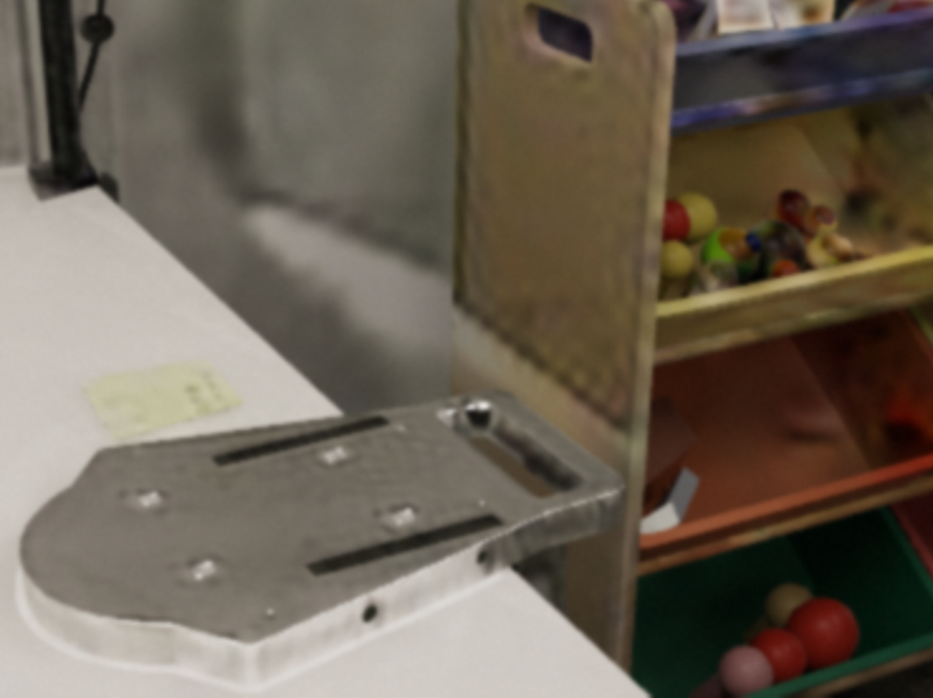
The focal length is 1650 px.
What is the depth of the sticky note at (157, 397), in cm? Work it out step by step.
Actual span ≈ 7.6 cm
Edges: (96, 410), (227, 384)
Span in the image = √((227 - 96)² + (410 - 384)²) = 134 px
Distance = focal length · actual span / span in the image = 1650 · 7.6 / 134 = 93.6 cm
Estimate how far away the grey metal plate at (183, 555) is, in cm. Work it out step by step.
Actual span ≈ 28.0 cm
Edges: (25, 589), (624, 498)
Span in the image = √((624 - 25)² + (589 - 498)²) = 606 px
Distance = focal length · actual span / span in the image = 1650 · 28.0 / 606 = 76.2 cm
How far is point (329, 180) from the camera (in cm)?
156.7
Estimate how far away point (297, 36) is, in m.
1.496
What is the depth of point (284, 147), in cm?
153.3
